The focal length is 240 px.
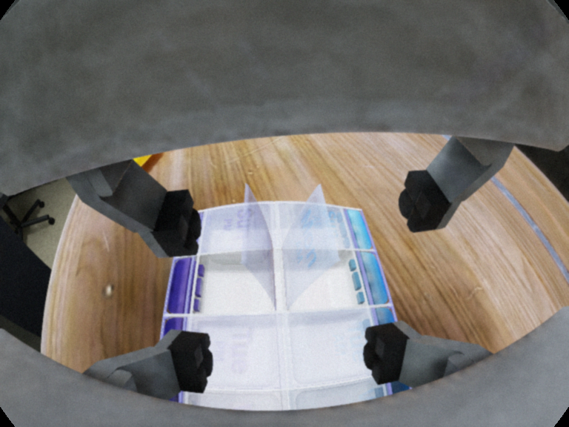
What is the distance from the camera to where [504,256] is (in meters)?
0.141

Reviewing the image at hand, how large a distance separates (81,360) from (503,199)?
1.315ft

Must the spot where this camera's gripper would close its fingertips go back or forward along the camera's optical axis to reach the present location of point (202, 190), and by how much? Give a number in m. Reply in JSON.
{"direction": "forward", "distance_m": 0.096}

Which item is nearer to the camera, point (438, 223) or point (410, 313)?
point (438, 223)

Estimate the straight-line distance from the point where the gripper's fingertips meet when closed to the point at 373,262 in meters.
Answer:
0.065

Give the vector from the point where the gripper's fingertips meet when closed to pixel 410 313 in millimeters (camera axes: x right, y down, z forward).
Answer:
(72, 7, 36)

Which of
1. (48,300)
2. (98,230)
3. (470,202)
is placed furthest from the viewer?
(470,202)

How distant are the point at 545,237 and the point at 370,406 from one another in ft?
1.060

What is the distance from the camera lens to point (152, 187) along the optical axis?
0.070 metres

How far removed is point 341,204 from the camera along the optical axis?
17.2 cm

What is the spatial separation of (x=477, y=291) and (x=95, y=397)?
19.7cm

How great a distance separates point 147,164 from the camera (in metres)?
0.196

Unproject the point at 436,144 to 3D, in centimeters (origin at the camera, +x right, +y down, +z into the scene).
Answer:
(19.8, -8.9, 25.5)

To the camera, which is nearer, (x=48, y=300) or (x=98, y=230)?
(x=48, y=300)

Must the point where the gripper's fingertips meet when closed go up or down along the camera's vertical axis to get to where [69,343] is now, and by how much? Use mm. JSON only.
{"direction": "down", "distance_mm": 28}

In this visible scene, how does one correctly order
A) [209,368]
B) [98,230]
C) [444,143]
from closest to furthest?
[209,368] → [98,230] → [444,143]

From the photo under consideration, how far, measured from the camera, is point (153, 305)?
11.2 cm

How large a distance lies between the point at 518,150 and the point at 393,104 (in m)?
0.573

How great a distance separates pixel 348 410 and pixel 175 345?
0.058m

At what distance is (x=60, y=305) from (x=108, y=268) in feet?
0.159

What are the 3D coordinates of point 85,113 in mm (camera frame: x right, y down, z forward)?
(-33, -16, 27)

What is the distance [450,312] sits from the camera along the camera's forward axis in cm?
11.4

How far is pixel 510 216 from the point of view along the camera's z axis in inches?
6.88

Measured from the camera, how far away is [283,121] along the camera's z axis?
0.034m

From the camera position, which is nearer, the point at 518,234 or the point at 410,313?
the point at 410,313

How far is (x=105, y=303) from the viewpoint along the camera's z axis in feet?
0.352

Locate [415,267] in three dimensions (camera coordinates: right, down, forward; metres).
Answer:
(0.086, 0.035, 0.137)
